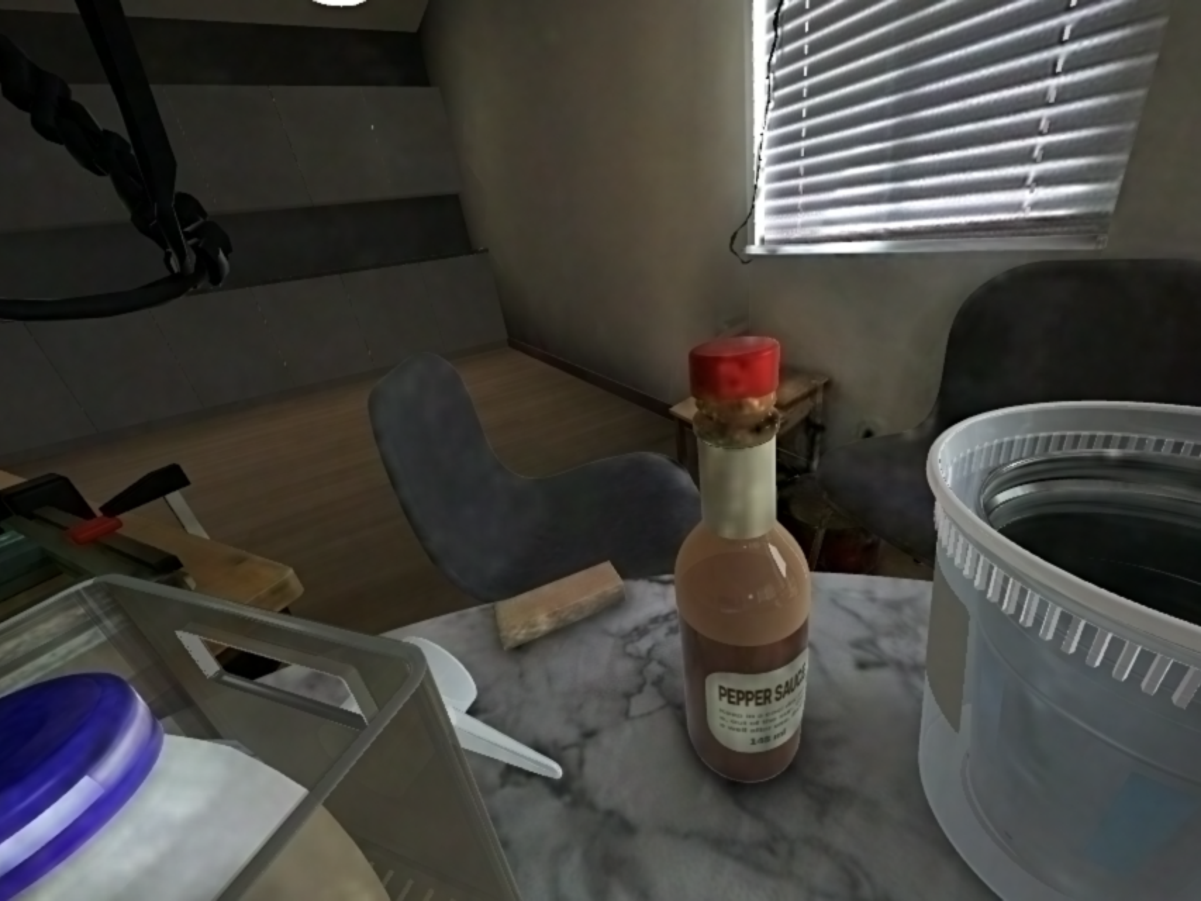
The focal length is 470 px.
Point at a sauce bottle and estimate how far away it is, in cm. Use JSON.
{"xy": [742, 708], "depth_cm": 16.8}
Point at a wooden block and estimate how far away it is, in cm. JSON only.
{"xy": [538, 613], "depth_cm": 27.2}
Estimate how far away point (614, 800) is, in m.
0.193
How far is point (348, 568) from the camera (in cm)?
163.4
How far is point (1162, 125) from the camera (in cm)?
78.6
